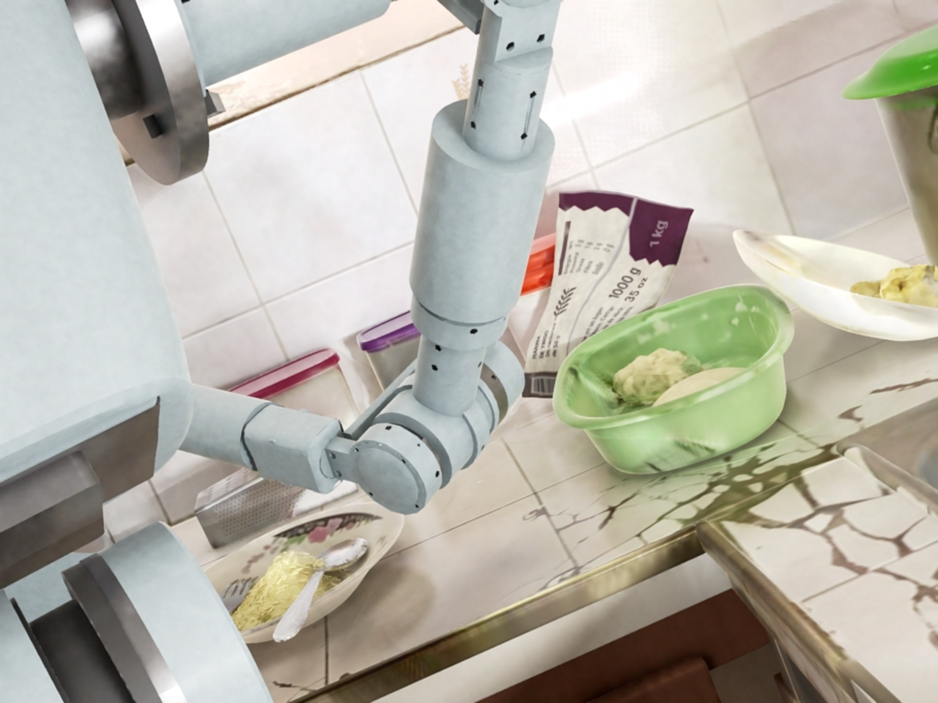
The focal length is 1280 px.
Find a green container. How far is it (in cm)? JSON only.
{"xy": [733, 324], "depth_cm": 125.3}
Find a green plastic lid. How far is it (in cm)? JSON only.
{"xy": [904, 66], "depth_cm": 107.9}
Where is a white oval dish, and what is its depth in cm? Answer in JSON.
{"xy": [820, 291], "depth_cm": 104.5}
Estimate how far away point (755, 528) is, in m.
0.887
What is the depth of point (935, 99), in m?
1.067
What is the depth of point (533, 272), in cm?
136.8
